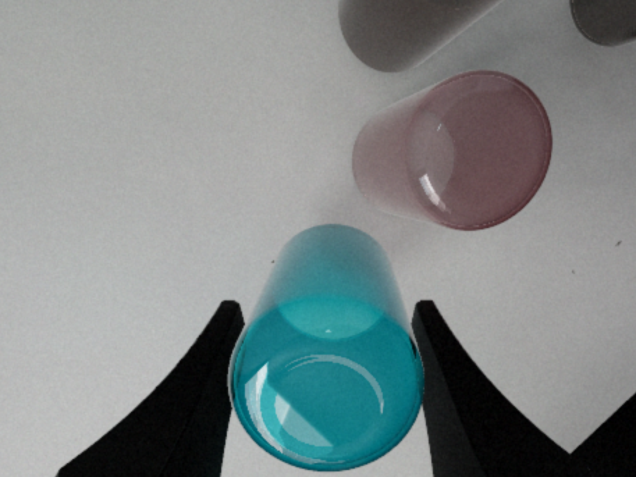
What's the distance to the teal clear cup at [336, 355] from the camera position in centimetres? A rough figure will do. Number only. 10
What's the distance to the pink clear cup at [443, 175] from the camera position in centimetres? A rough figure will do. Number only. 14
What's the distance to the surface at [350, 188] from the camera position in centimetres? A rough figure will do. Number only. 24
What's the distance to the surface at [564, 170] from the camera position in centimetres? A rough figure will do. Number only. 25
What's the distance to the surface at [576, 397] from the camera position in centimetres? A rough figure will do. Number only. 28
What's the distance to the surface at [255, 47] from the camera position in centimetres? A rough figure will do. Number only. 22
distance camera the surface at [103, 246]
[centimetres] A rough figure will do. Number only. 23
